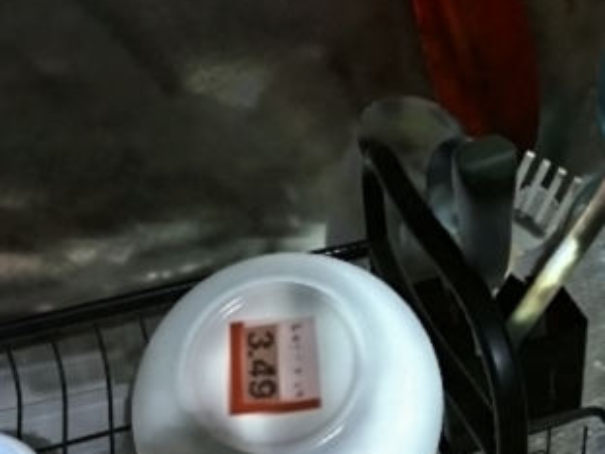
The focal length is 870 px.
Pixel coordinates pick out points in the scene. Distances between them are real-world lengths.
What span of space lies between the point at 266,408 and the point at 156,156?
0.656 feet

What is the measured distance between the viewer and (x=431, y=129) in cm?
37.5

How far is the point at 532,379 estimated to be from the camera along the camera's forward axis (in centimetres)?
42.2

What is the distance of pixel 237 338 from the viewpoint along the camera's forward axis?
0.282m

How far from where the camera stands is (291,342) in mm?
279

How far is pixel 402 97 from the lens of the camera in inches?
14.09

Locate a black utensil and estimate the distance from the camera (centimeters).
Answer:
[489, 181], 21.9 centimeters

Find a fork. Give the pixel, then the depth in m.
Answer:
(526, 233), 0.350 m

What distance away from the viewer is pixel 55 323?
0.427 metres

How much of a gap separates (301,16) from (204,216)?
11.7 cm

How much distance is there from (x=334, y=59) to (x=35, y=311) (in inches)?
7.98

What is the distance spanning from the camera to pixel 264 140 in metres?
0.443

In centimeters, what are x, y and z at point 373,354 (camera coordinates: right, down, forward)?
(2.2, 4.0, 27.3)

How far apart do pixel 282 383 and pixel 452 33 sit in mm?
199

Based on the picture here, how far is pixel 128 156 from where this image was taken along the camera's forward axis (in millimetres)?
438

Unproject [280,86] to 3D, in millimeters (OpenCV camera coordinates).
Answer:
(-10, -68, 428)

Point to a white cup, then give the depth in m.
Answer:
[272, 357], 0.277 m
